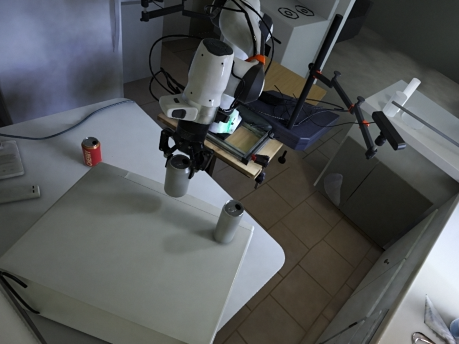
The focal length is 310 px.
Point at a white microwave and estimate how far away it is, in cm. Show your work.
Pixel: (74, 265)
Edge pixels: (33, 223), (229, 299)
Apparent span = √((229 - 33)² + (299 - 223)²) = 210 px
Real span ≈ 52.7 cm
Depth = focal length · real span / apparent span = 310 · 52.7 / 210 = 77.8 cm
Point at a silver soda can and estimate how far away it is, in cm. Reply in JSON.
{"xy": [180, 166], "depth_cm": 79.7}
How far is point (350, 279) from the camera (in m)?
2.203
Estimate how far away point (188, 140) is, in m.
0.742
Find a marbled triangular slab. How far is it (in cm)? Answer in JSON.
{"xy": [439, 329], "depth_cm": 103.5}
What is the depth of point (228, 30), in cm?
87.7
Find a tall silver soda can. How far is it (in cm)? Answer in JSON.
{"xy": [224, 228], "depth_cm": 83.1}
